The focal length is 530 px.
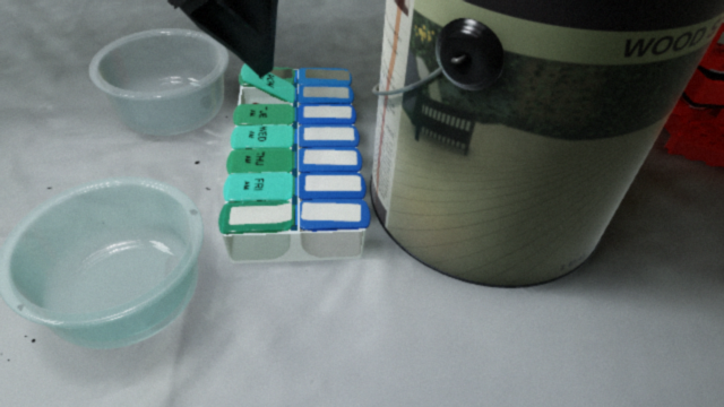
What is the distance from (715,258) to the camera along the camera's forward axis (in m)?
0.358

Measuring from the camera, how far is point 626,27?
0.686 feet

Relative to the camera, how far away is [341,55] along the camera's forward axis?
20.43 inches

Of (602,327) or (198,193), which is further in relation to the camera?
(198,193)

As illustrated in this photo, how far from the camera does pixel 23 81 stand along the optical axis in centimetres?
46.6

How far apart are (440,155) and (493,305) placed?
0.347 ft

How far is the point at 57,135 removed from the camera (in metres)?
0.418

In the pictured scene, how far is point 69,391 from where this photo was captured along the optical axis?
0.904 ft

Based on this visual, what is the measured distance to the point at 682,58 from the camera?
9.10 inches

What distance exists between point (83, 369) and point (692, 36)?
33.7 centimetres

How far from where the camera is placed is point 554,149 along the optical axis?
254 millimetres

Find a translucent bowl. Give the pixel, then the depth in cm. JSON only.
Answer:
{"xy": [149, 98], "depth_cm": 37.8}

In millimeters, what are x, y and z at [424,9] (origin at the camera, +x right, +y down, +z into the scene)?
(29, -89, 242)

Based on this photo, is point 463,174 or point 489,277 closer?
point 463,174

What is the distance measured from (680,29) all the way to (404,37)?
0.394 feet

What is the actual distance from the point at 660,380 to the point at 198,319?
263 millimetres

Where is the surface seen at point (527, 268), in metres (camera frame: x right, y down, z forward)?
(0.101, 0.040, 0.321)

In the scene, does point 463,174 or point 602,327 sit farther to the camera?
point 602,327
